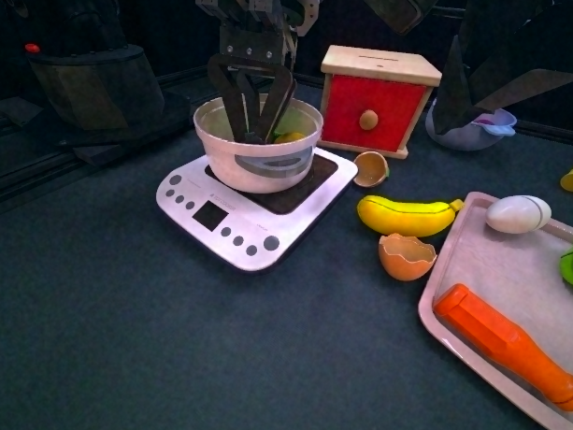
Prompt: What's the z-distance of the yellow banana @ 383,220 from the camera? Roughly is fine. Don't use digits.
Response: Eight inches.

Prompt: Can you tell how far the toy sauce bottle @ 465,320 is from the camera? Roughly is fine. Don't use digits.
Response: Six inches.

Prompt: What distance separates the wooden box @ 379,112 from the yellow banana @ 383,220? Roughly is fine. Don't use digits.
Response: Seven inches.

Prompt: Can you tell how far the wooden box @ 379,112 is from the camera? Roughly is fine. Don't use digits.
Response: Twelve inches.

